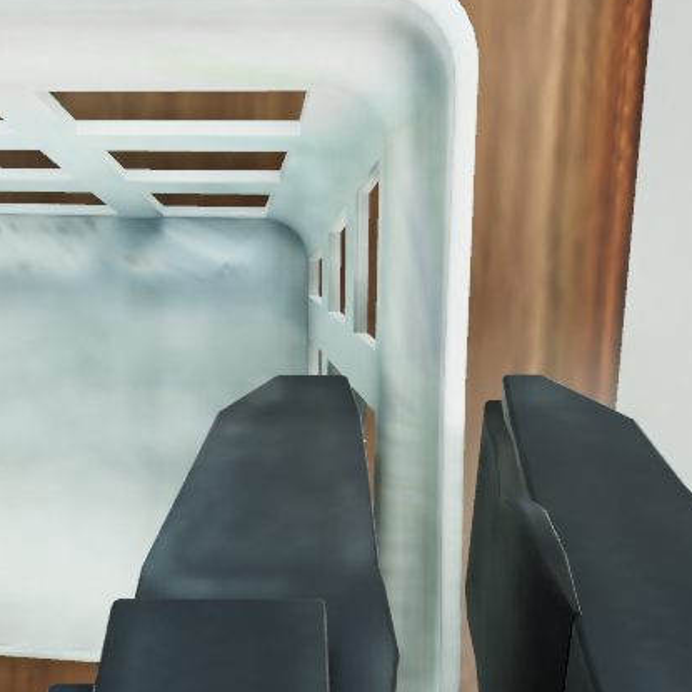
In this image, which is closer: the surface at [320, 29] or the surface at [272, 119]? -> The surface at [320, 29].
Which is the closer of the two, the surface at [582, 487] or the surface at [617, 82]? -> The surface at [582, 487].
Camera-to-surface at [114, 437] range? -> Approximately 16.7 cm.
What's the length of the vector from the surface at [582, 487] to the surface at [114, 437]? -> Approximately 8.8 cm.
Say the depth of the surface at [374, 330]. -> Approximately 16.4 cm.
